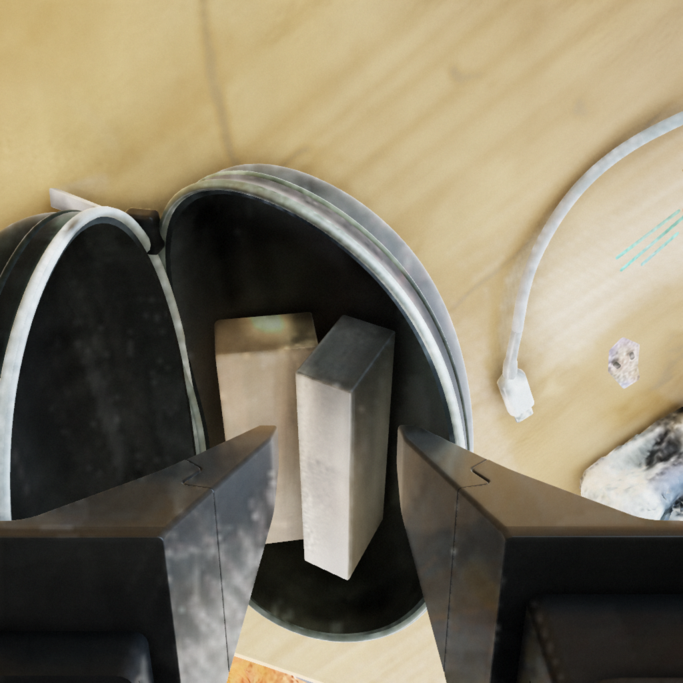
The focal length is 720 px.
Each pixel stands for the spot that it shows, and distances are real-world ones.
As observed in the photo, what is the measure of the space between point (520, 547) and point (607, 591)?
14 mm

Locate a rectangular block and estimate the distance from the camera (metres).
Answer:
(360, 385), 0.163 metres

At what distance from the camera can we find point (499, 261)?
8.27 inches

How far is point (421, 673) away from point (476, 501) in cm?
30.5

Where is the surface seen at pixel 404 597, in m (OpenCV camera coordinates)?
(0.019, 0.076, 0.214)

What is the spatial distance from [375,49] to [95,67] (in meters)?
0.06

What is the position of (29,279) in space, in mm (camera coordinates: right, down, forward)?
(-51, -10, 118)

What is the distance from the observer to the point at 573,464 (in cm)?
29.4

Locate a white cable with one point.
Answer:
[515,390]

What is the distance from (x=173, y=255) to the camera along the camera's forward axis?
0.15 m

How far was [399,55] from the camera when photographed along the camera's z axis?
0.16 meters

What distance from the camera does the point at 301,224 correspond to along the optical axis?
16.4 centimetres

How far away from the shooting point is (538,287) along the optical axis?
223 millimetres

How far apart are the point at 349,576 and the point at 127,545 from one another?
0.421 feet

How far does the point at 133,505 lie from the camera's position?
98mm

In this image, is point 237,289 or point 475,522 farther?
point 237,289

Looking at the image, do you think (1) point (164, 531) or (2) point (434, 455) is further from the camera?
(2) point (434, 455)

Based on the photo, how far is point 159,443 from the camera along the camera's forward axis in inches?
7.64

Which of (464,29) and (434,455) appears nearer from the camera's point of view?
(434,455)
